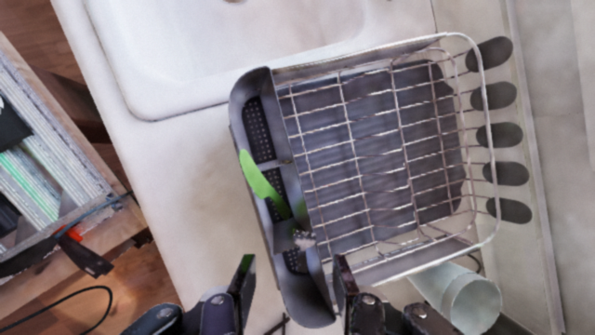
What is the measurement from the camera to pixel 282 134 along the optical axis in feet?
0.810

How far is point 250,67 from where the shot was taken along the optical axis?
34.9 cm

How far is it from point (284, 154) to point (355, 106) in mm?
181

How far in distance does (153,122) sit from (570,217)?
0.679m

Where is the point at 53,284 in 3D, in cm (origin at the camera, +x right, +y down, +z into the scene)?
(-45.0, 21.5, 39.9)

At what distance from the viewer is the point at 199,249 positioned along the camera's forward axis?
0.370m

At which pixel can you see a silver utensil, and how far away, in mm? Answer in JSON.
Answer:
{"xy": [299, 239], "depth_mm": 243}

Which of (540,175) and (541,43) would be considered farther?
(540,175)

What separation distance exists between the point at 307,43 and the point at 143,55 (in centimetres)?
36.8

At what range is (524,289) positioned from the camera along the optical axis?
0.435 metres

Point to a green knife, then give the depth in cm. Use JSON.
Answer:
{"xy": [254, 181], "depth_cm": 22.4}

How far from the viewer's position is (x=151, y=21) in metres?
0.411

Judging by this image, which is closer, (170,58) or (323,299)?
(323,299)

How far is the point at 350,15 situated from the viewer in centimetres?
40.7

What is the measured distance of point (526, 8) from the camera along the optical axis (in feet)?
1.039

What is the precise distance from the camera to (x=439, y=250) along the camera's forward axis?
35.0cm

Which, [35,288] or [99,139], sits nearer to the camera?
[35,288]

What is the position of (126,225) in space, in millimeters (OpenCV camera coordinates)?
(-327, 111, 414)

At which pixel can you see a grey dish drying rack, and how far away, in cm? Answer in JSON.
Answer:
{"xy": [343, 145], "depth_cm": 37.6}

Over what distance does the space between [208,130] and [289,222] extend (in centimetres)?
19.9
